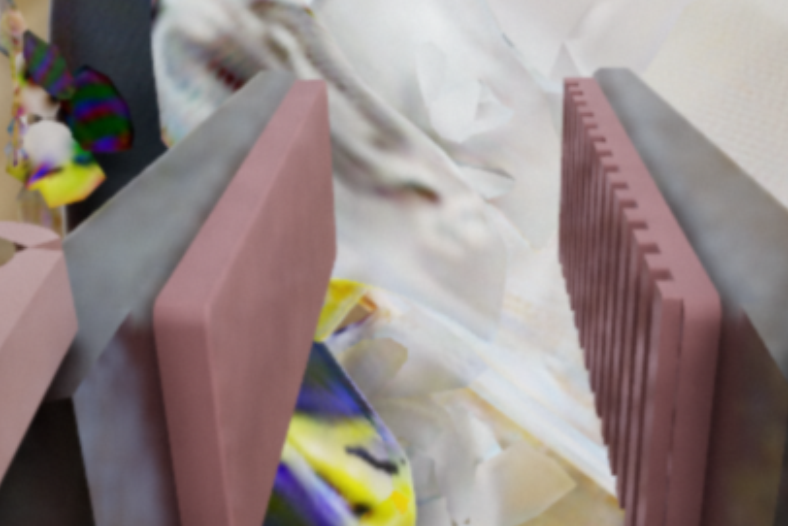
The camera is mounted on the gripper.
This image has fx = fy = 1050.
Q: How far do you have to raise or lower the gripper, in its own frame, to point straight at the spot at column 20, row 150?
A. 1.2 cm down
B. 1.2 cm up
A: A.
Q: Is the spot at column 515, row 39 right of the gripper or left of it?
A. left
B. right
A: B.
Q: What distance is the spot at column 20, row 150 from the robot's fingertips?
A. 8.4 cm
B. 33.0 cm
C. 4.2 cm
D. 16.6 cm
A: A.
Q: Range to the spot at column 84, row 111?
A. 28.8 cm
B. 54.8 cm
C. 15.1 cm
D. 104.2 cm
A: C.
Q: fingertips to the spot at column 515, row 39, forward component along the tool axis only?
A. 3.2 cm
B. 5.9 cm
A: B.
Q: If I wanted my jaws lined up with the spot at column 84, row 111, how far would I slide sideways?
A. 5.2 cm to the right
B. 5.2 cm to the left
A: B.
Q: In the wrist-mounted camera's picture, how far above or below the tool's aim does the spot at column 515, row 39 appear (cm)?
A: 0.3 cm up
